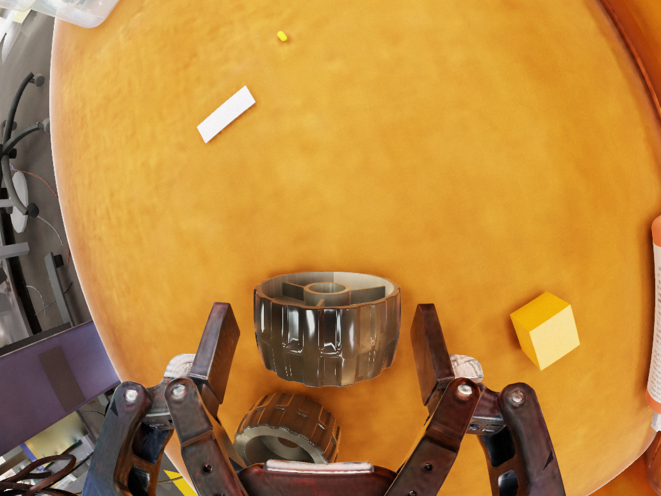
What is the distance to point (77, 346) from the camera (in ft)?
0.79

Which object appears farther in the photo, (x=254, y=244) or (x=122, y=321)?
(x=122, y=321)

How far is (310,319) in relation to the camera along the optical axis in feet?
0.31

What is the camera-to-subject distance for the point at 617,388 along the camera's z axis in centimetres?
13.2

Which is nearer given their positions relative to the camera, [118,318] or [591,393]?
[591,393]

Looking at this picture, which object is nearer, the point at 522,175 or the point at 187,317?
the point at 522,175

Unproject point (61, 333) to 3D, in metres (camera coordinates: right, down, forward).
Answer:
(-0.287, 0.097, 0.229)

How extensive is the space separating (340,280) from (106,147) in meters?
0.19

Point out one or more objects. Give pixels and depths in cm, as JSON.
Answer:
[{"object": "dark toy wheel", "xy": [321, 339], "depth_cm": 9.6}, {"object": "coiled cable", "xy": [74, 459], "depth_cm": 15.7}, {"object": "small yellow block", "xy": [535, 320], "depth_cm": 12.0}]

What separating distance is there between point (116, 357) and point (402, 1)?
33.8cm

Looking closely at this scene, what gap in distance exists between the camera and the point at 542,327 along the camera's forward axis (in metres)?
0.11

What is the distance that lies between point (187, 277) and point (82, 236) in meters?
0.12

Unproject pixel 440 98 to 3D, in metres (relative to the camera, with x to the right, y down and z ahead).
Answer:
(0.055, -0.073, 0.132)

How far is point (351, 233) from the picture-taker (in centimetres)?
14.9

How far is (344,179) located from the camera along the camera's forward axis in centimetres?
14.6

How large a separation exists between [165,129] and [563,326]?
0.24 metres

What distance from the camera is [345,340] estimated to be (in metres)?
0.10

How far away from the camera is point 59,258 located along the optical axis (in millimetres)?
821
